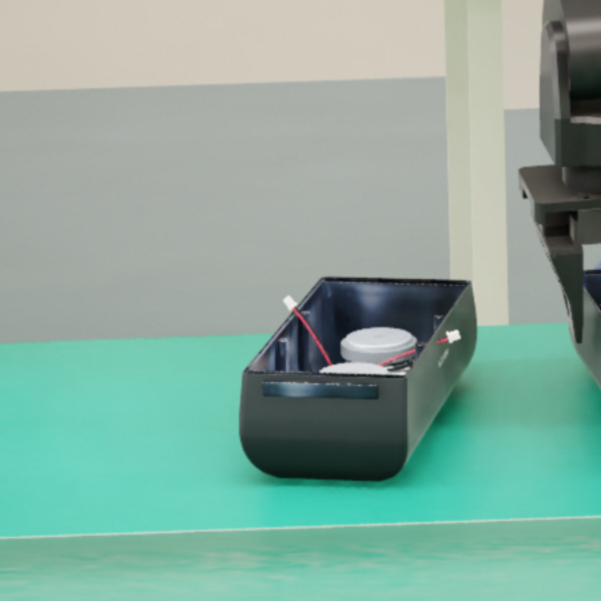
1. I'd like the distance from the camera to the point at column 394, row 416.
about 209 centimeters
2. Give the depth of the point at column 596, row 596 relative to the camera.
about 192 centimeters
3. Give me the range from the camera to the point at column 39, row 582.
about 198 centimeters
4. For this image, determine the depth of the point at column 554, row 191.
about 216 centimeters
5. Length of the straight line joining the point at column 596, row 596 and the point at column 482, row 569?
about 7 centimeters
6. What's the depth of the point at column 287, row 550 in this frame?
about 201 centimeters
